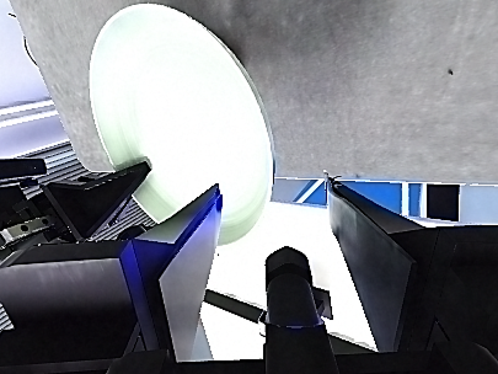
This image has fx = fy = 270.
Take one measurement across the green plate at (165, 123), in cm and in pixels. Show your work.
Real size ≈ 19.4 cm
Opposite edges: (125, 8), (241, 242)
Size in the image = √((241 − 125)² + (242 − 8)²) = 261 px
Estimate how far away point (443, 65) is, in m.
0.28
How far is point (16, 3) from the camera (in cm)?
63.8
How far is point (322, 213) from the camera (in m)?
0.42
